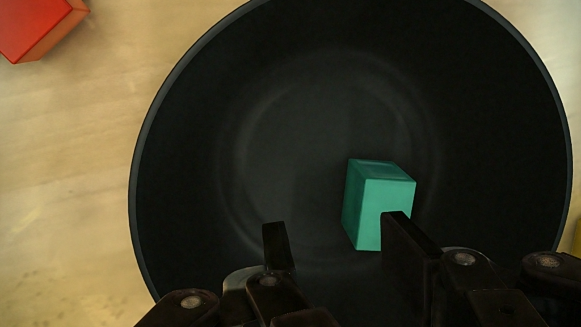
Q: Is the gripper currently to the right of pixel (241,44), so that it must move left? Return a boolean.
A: True
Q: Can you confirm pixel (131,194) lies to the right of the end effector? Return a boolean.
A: False
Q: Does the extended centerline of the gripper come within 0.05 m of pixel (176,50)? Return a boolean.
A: False
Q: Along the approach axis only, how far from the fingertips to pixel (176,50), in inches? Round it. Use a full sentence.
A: To be level with pixel (176,50), the gripper must still advance 3 in.
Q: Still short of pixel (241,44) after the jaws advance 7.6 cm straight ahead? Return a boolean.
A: False
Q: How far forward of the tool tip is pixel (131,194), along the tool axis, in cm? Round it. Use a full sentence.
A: To be level with pixel (131,194), the gripper must still advance 2 cm.
